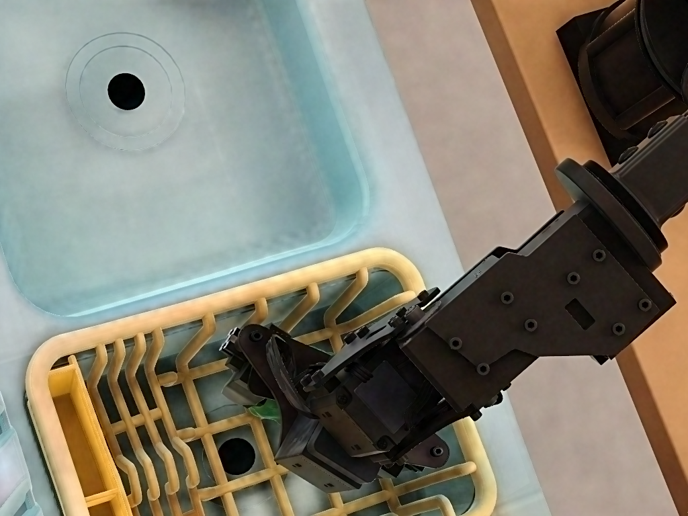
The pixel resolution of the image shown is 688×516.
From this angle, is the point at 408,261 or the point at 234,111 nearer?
the point at 408,261

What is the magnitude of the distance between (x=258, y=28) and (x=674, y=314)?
0.289m

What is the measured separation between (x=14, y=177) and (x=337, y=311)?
0.158 metres

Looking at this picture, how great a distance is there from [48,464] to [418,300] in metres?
0.202

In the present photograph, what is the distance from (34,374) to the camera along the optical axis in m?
0.714

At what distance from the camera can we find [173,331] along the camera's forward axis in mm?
750

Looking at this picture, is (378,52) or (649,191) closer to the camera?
(649,191)

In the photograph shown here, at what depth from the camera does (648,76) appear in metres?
0.918

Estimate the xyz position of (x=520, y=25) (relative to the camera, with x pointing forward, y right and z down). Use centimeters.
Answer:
(98.5, 9.8, -12.9)

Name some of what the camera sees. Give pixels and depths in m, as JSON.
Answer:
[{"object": "yellow dish rack", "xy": [81, 469], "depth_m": 0.755}]

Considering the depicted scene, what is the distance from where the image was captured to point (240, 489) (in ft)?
2.629

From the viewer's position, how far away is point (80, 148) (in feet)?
2.665

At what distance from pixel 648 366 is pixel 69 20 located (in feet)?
1.194

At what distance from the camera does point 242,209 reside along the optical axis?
2.733 feet

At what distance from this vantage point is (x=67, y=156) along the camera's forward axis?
80.9 centimetres

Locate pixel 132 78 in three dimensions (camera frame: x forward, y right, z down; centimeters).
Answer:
(85.8, -10.2, -8.7)

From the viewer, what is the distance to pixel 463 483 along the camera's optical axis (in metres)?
0.795

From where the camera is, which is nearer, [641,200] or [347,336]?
[641,200]
